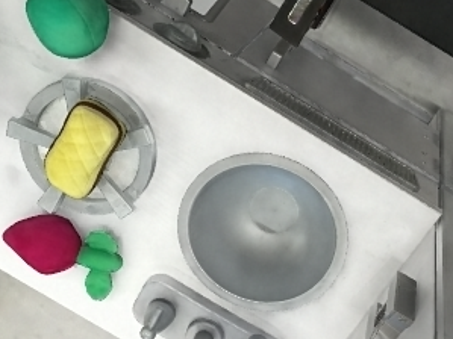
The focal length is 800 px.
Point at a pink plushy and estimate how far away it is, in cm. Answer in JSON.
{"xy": [41, 253], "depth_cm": 76.4}
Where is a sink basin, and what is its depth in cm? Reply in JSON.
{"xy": [259, 242], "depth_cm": 82.9}
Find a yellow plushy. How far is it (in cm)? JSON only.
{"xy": [88, 121], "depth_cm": 67.7}
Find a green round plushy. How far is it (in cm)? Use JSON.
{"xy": [70, 20], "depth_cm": 65.0}
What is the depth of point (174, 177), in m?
0.75
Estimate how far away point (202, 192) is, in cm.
76.7
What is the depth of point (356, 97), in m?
0.89
